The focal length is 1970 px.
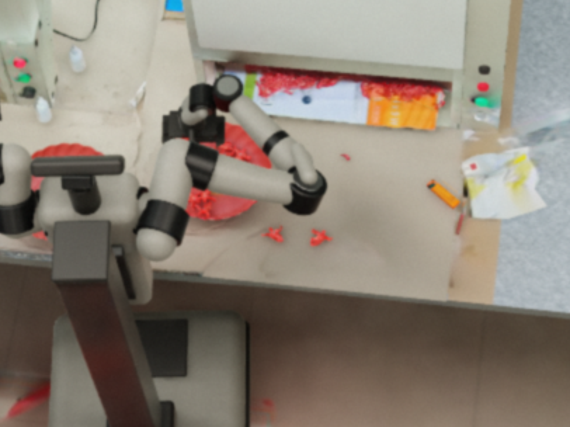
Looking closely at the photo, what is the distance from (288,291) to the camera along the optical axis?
506.9 centimetres

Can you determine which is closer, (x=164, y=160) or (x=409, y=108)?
(x=164, y=160)

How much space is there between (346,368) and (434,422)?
0.26 m

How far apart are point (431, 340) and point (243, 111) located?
1.15 metres

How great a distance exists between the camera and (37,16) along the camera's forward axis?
14.106ft

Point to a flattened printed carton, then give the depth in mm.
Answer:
(347, 106), 4479 mm

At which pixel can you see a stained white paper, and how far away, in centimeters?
[514, 197], 437.0 centimeters

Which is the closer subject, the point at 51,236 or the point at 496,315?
the point at 51,236

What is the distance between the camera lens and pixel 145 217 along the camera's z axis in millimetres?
3869

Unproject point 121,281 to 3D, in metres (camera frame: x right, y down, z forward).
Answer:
(-0.330, 0.137, 3.976)

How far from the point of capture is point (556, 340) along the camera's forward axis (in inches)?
195.66

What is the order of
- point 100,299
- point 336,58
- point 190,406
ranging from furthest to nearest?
point 190,406 → point 336,58 → point 100,299

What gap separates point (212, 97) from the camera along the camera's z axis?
4.13m

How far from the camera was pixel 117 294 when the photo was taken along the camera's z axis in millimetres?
3908

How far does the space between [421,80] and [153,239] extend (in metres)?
0.90

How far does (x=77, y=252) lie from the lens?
12.397ft

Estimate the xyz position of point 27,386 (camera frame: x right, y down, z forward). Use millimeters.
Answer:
(-652, 439, 4989)

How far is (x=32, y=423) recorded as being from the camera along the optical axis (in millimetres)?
4945

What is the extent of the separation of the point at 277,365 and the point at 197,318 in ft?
0.91
